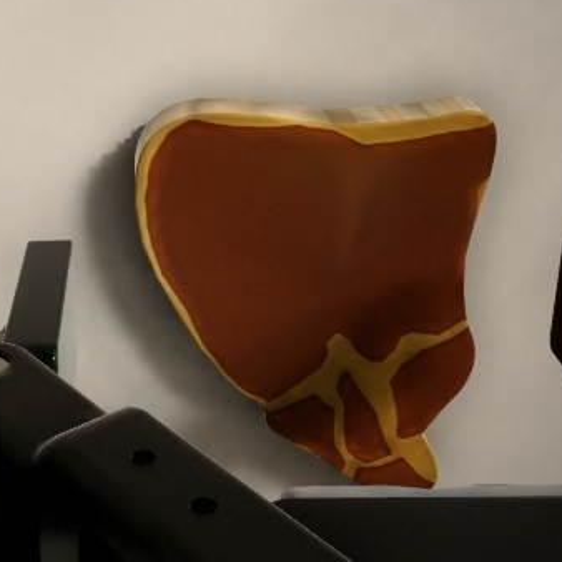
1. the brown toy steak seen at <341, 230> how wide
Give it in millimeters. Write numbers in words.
fifty-six millimetres
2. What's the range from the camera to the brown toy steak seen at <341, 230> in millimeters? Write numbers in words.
one hundred eighty-five millimetres
